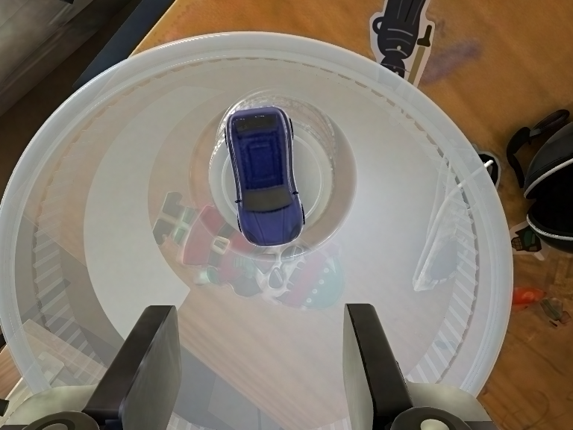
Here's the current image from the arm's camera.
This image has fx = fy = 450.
**Question:** How far apart, point to point, are the small blue toy car near (262, 225) and the black oval case near (558, 217) (centimeters)?
**Answer:** 26.6 cm

**Question:** The length of the small blue toy car is what (centimeters)?
**Answer:** 6.7 cm

**Question:** I'm curious how wide the small blue toy car is. Answer in centimeters.
**Answer:** 2.9 cm

